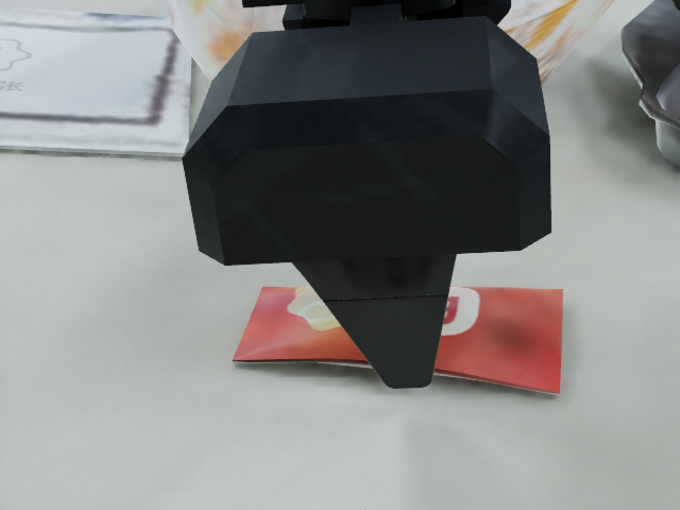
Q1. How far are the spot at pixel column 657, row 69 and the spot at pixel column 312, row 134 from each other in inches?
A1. 10.8 inches

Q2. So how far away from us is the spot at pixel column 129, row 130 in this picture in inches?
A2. 16.9 inches

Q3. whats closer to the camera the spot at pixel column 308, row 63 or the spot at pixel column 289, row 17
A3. The spot at pixel column 308, row 63

